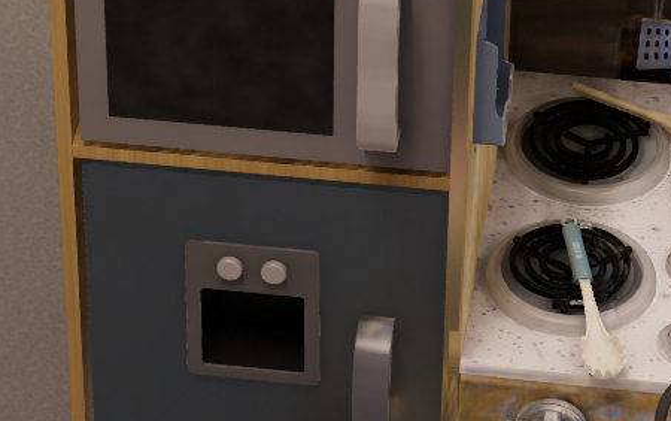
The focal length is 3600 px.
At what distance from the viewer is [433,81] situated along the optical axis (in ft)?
8.824

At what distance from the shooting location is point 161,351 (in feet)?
9.512

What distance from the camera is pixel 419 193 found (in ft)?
9.061

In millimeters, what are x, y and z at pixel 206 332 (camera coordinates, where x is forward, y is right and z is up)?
(2907, -104, -98)

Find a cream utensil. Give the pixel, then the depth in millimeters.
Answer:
(604,365), 2839 millimeters

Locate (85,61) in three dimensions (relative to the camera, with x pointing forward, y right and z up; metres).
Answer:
(2.721, -0.189, 0.112)

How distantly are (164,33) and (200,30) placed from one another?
2.8 cm

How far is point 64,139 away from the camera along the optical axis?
109.14 inches

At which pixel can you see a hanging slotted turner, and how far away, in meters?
(643, 33), 3.074 meters

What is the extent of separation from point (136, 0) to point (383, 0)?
198 mm

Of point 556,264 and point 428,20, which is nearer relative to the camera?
point 428,20

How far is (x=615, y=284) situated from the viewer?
288.9 centimetres

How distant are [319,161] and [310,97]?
67 millimetres

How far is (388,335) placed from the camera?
9.288ft

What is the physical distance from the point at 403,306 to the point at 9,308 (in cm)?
76.9

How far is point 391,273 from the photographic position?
9.235 ft

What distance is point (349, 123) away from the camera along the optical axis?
2.725 meters
